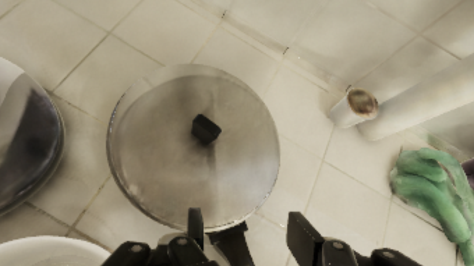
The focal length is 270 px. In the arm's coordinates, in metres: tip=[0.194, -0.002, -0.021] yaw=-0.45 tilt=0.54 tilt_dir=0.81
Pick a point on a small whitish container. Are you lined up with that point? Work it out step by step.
Small whitish container: pixel (354, 105)
Where the gripper would land: (212, 227)
Error right in the picture ≈ 0.195 m
Error up in the picture ≈ 0.161 m
Picture right, in the arm's axes = (cos(yaw), sin(yaw)) = (cos(-0.45), sin(-0.45)) = (0.900, -0.435)
Picture up, in the arm's axes = (-sin(yaw), cos(yaw)) = (0.435, 0.900)
Move = error right × picture right + error up × picture up = 0.195 × (0.900, -0.435) + 0.161 × (0.435, 0.900) = (0.246, 0.060) m
Goal = tip + move = (0.194, -0.002) + (0.246, 0.060) = (0.440, 0.058) m
Distance to move = √(0.246² + 0.060²) = 0.253 m
Lined up (within 0.02 m)? 0.253 ≥ 0.02, so no
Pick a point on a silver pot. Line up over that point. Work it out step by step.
Silver pot: pixel (240, 263)
Where the gripper would land: (212, 227)
Error right in the picture ≈ 0.028 m
Error up in the picture ≈ -0.030 m
Picture right, in the arm's axes = (cos(yaw), sin(yaw)) = (cos(-0.45), sin(-0.45)) = (0.900, -0.435)
Picture up, in the arm's axes = (-sin(yaw), cos(yaw)) = (0.435, 0.900)
Move = error right × picture right + error up × picture up = 0.028 × (0.900, -0.435) + (-0.030) × (0.435, 0.900) = (0.012, -0.039) m
Goal = tip + move = (0.194, -0.002) + (0.012, -0.039) = (0.206, -0.041) m
Distance to move = √(0.012² + (-0.039)²) = 0.041 m
Lined up before the move (within 0.02 m)? 0.041 ≥ 0.02, so no
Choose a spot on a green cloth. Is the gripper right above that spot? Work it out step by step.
Green cloth: pixel (424, 170)
Where the gripper would land: (212, 227)
Error right in the picture ≈ 0.305 m
Error up in the picture ≈ 0.085 m
Picture right, in the arm's axes = (cos(yaw), sin(yaw)) = (cos(-0.45), sin(-0.45)) = (0.900, -0.435)
Picture up, in the arm's axes = (-sin(yaw), cos(yaw)) = (0.435, 0.900)
Move = error right × picture right + error up × picture up = 0.305 × (0.900, -0.435) + 0.085 × (0.435, 0.900) = (0.311, -0.056) m
Goal = tip + move = (0.194, -0.002) + (0.311, -0.056) = (0.505, -0.058) m
Distance to move = √(0.311² + (-0.056)²) = 0.316 m
Lined up (within 0.02 m)? 0.316 ≥ 0.02, so no
